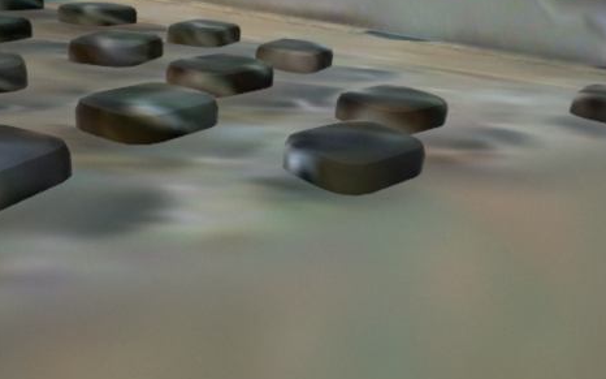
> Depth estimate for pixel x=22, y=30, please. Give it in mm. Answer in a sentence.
Pixel x=22, y=30 lies at roughly 223 mm from the camera.
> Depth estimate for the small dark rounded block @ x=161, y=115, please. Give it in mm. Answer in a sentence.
The small dark rounded block @ x=161, y=115 lies at roughly 133 mm from the camera.
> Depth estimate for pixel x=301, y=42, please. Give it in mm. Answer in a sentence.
Pixel x=301, y=42 lies at roughly 231 mm from the camera.
